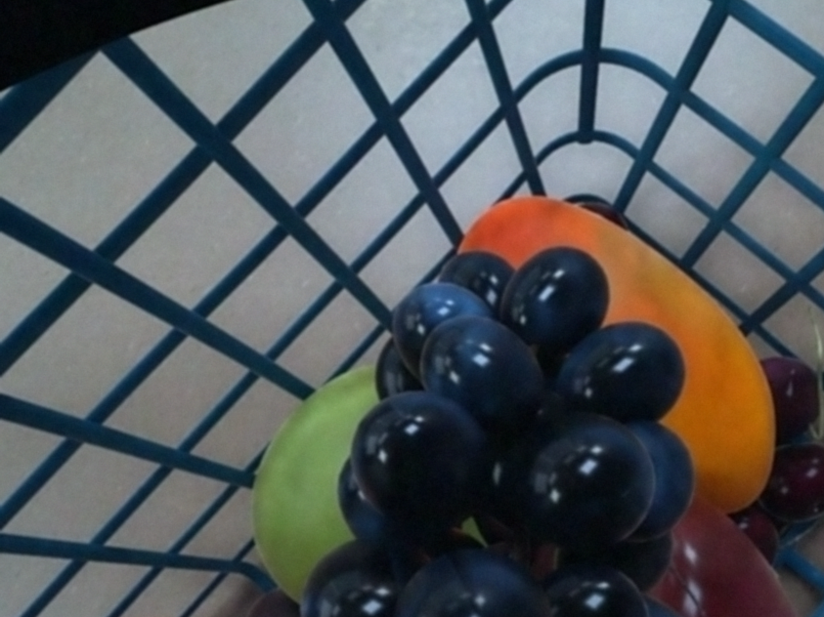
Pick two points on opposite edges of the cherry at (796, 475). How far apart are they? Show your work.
Physical size ~ 2.4 cm
Endpoints: (780, 446), (819, 516)
Size in pixels = sqrt((819 - 780)**2 + (516 - 446)**2) = 80 px
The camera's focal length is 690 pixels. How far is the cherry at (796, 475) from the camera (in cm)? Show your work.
Distance from the camera = focal length * physical size / size in pixels = 690 * 2.4 / 80 = 20.7 cm
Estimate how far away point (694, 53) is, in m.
0.165
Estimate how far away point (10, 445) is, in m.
0.244
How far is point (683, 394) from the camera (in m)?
0.181
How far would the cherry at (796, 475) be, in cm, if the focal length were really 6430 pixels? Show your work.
Distance from the camera = focal length * physical size / size in pixels = 6430 * 2.4 / 80 = 192.9 cm
